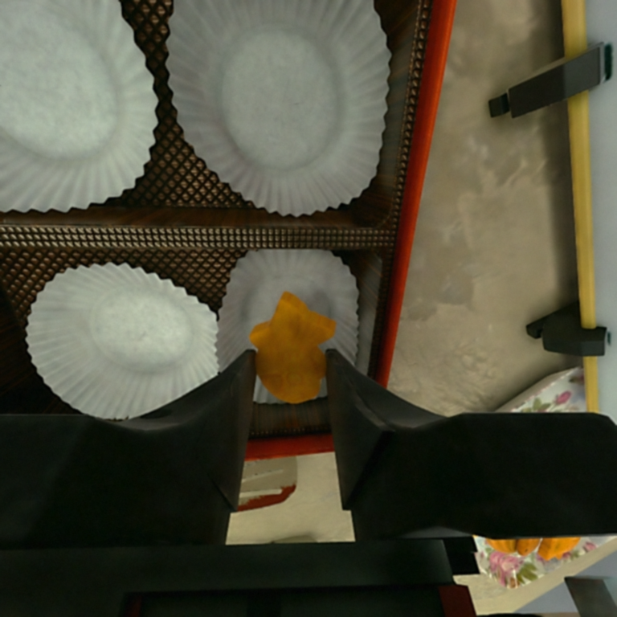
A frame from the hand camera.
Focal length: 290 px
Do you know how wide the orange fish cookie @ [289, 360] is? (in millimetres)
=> 41
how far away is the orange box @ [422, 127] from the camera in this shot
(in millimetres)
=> 98
